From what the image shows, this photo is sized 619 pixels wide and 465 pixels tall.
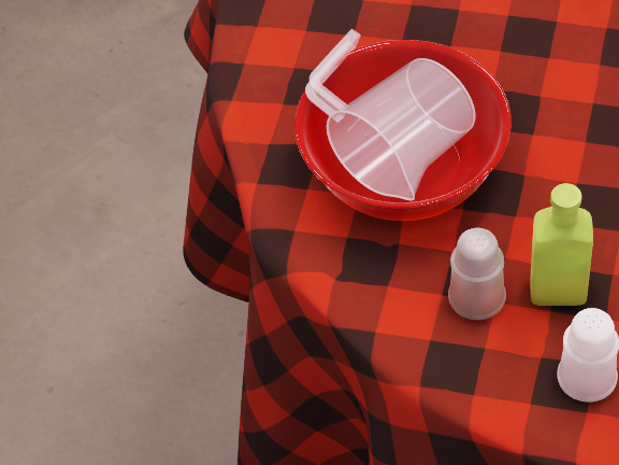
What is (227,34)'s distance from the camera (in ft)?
4.993

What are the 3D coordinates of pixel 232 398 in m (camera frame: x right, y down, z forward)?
(-0.092, 0.198, 2.172)

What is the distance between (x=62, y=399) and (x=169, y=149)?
39.3 cm

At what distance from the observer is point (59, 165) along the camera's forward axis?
2.397 metres

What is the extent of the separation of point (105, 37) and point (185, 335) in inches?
20.12

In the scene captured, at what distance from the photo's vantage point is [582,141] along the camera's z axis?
1432 millimetres

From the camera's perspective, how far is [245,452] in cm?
161.6

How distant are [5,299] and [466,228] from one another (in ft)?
3.354

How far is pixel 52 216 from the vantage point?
92.46 inches

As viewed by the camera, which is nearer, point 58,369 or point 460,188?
point 460,188

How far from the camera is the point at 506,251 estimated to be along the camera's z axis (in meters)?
1.375

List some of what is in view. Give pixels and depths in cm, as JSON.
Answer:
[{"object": "green bottle", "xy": [561, 253], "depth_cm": 128.6}, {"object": "translucent shaker", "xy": [483, 275], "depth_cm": 130.1}, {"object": "white shaker", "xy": [596, 352], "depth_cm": 125.0}]

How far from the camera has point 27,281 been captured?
7.519 feet

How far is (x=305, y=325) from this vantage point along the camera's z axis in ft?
4.609

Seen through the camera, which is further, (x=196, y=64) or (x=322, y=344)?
(x=196, y=64)

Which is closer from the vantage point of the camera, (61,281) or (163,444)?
(163,444)

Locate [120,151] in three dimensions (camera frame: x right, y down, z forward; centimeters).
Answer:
(-24.9, -10.7, 240.4)

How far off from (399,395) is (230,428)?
849 mm
